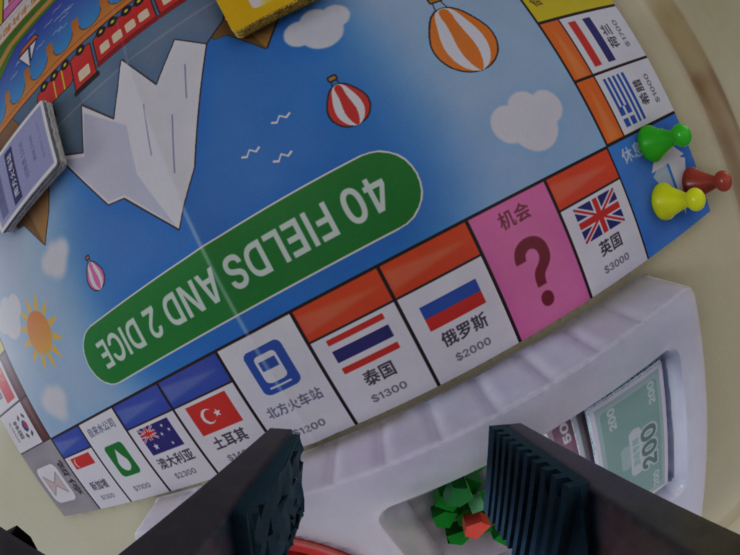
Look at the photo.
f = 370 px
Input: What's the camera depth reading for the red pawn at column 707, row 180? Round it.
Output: 11 centimeters.
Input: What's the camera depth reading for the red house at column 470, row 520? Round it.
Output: 13 centimeters.
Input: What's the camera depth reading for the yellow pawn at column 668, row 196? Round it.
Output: 12 centimeters.
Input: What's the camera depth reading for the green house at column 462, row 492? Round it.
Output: 13 centimeters.
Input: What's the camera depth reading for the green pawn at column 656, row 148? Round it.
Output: 12 centimeters.
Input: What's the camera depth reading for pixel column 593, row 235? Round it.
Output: 13 centimeters.
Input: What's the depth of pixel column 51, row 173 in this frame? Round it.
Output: 12 centimeters.
